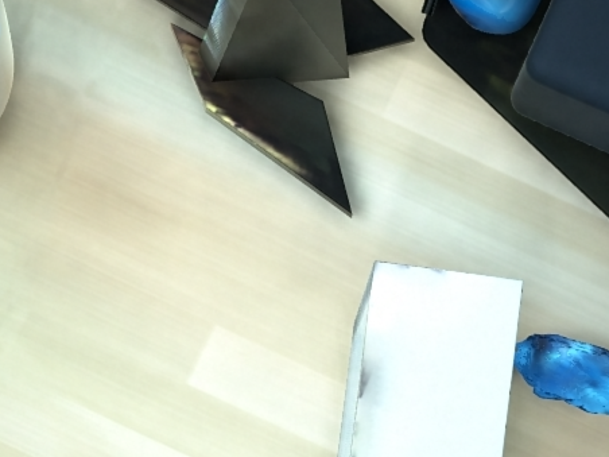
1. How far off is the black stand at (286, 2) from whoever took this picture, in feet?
4.5 feet.
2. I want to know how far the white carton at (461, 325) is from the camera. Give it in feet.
4.3 feet.
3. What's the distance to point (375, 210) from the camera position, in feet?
4.9 feet.
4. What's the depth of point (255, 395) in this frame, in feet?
4.8 feet.
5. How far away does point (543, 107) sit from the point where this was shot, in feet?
4.8 feet.
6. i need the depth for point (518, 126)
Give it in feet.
4.9 feet.
